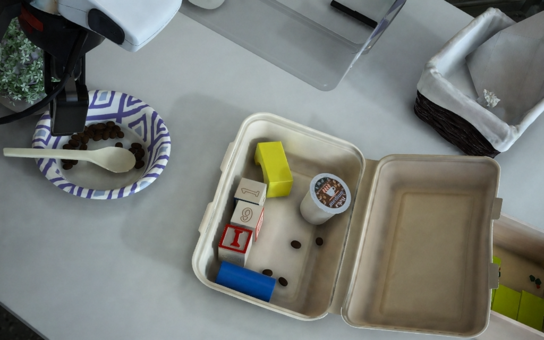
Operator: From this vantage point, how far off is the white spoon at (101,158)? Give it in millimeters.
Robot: 819 millimetres
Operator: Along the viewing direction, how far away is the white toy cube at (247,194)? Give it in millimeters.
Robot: 804 millimetres
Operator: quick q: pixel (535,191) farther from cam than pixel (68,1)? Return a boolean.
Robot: True
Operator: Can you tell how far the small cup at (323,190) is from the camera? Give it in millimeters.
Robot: 804 millimetres
